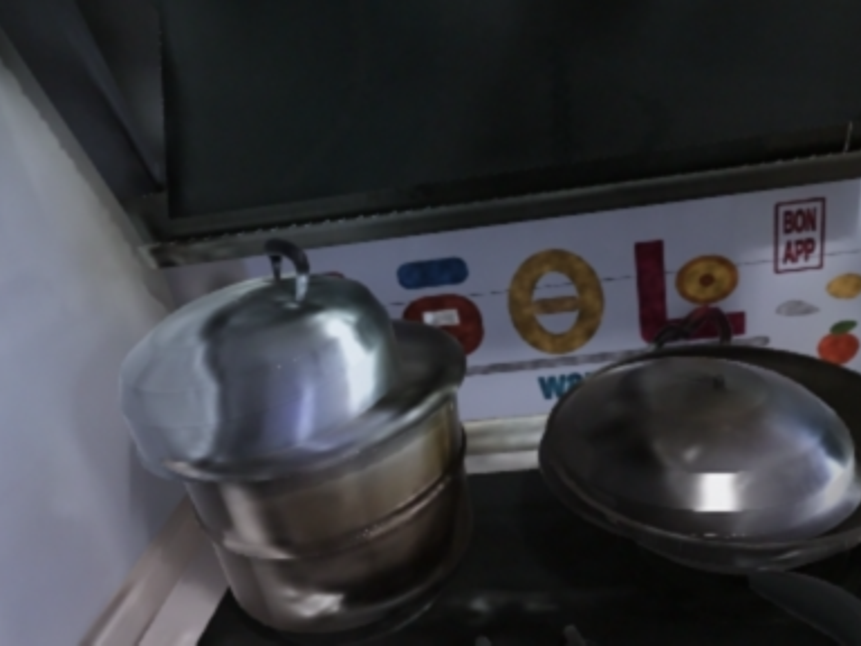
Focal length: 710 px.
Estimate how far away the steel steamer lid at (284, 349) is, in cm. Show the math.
Real size ≈ 26.3 cm
Edges: (141, 460), (365, 287)
Size in pixels = sqrt((365 - 141)^2 + (460 - 287)^2) = 283 px
Depth = focal length * real size / size in pixels = 710 * 26.3 / 283 = 66.0 cm
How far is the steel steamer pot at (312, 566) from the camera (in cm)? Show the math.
Real size ≈ 27.1 cm
Edges: (224, 570), (461, 424)
Size in pixels = sqrt((461 - 224)^2 + (570 - 424)^2) = 278 px
Depth = focal length * real size / size in pixels = 710 * 27.1 / 278 = 69.2 cm
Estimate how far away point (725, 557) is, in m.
0.57
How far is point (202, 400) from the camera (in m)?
0.60
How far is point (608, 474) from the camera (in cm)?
64.3
